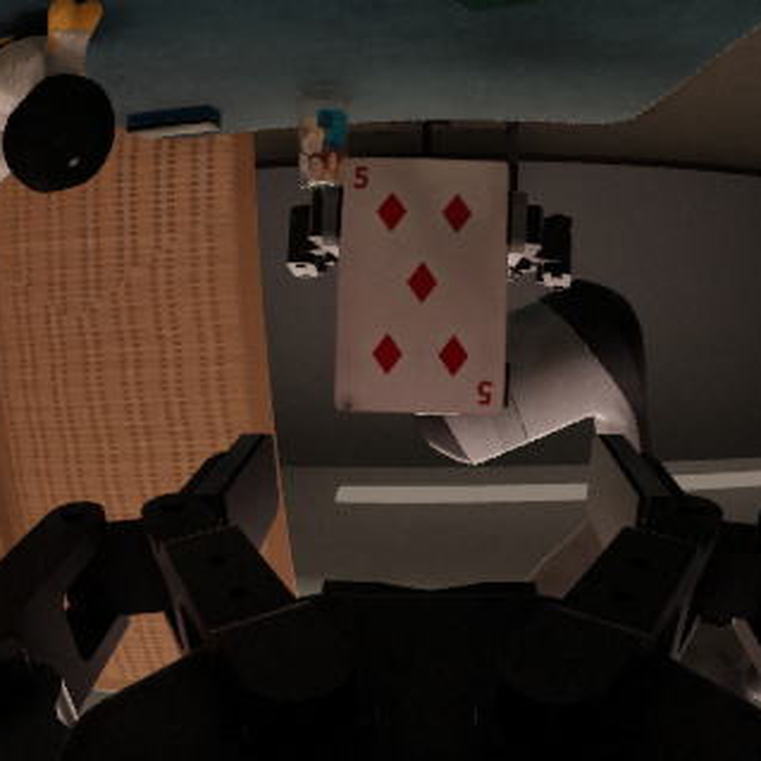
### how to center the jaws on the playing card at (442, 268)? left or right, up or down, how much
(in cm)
Move 0.3 cm right and 4.2 cm up to align with the playing card at (442, 268).

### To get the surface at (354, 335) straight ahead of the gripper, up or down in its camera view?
Up, toward the surface at (354, 335).

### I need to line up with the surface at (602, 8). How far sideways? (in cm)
12.7 cm right or so.

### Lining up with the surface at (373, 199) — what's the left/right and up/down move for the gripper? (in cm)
Move 2.1 cm left and 6.5 cm up.

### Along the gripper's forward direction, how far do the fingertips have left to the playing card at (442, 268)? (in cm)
6.6 cm forward.

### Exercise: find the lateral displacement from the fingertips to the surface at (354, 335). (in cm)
Maybe 2.7 cm left.

